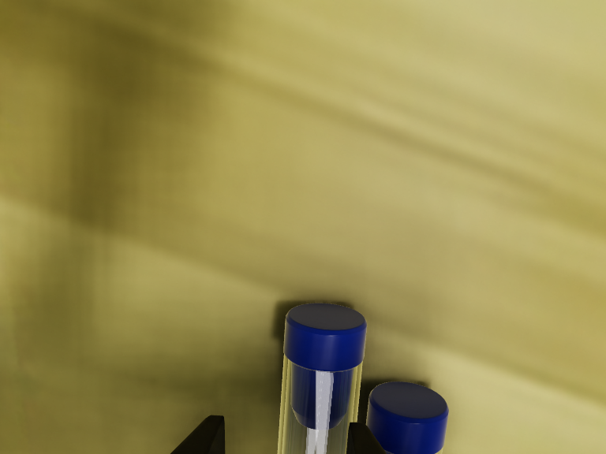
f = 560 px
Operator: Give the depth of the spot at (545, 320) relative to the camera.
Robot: 11.9 cm
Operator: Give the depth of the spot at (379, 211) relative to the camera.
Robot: 11.5 cm
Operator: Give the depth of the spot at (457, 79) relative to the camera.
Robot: 10.9 cm
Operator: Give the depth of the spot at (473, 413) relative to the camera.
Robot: 12.3 cm
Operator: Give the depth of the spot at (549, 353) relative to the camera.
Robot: 12.1 cm
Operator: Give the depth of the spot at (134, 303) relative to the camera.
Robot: 11.8 cm
